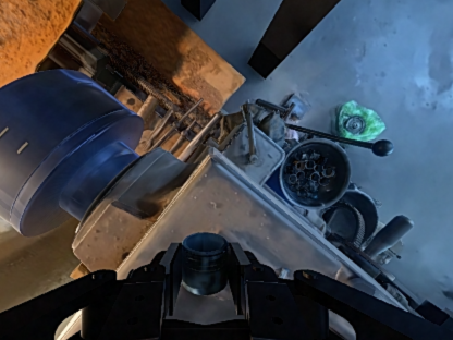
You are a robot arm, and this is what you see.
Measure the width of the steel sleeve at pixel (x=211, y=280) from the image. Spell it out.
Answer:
Three centimetres.
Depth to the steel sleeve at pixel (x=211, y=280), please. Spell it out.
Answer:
Eleven centimetres.
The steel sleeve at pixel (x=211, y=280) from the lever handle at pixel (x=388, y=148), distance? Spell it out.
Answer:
Fifty-nine centimetres.
